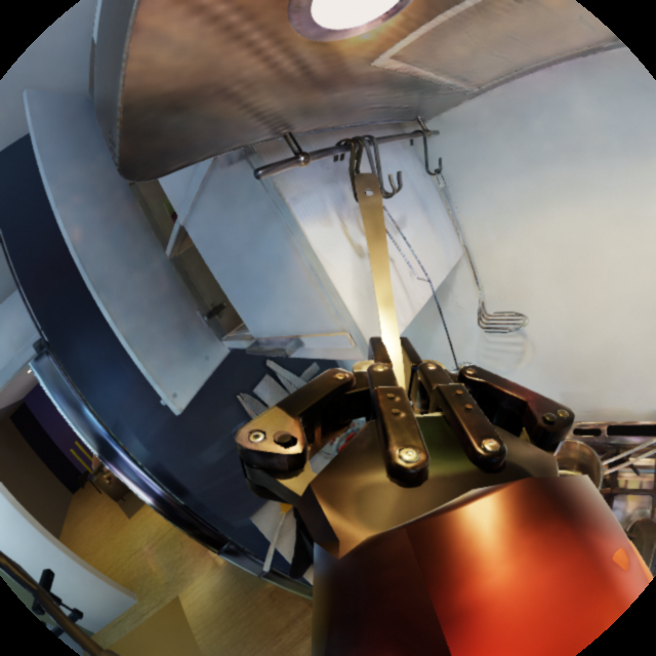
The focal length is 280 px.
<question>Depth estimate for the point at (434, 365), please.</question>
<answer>0.12 m</answer>
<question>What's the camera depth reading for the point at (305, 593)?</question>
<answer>0.95 m</answer>
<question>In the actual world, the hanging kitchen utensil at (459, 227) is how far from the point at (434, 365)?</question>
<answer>0.33 m</answer>
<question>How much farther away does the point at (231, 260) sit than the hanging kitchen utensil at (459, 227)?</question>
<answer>0.07 m</answer>
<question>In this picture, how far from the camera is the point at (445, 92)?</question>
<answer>0.24 m</answer>
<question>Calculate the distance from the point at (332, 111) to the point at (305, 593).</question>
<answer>1.67 m</answer>
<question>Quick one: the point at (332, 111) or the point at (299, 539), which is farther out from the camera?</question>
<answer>the point at (299, 539)</answer>
